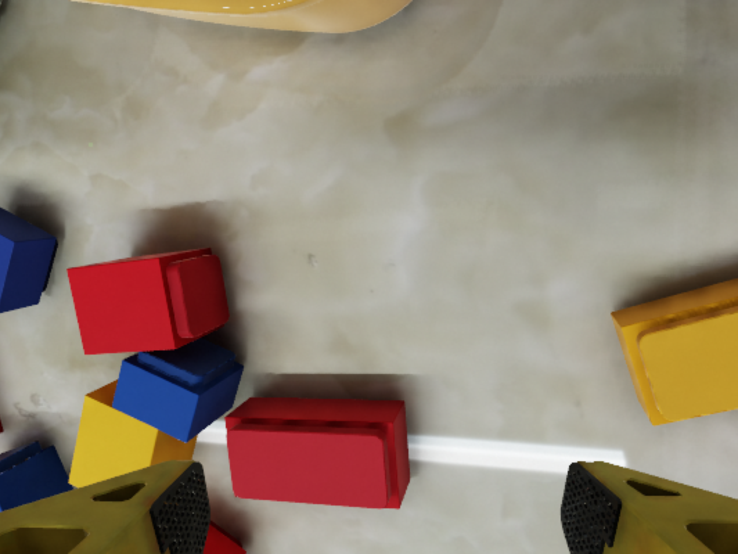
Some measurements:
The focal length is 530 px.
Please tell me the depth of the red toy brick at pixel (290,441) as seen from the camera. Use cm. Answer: It's roughly 18.4 cm from the lens.
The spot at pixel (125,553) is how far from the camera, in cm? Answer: 6.5 cm.
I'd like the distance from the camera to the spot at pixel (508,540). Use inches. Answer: Estimated at 7.6 in.
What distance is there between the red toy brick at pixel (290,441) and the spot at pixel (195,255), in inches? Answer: Roughly 3.0 in in a straight line.
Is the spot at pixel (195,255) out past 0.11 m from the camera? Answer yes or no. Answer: yes
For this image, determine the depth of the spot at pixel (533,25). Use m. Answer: It's 0.164 m away.
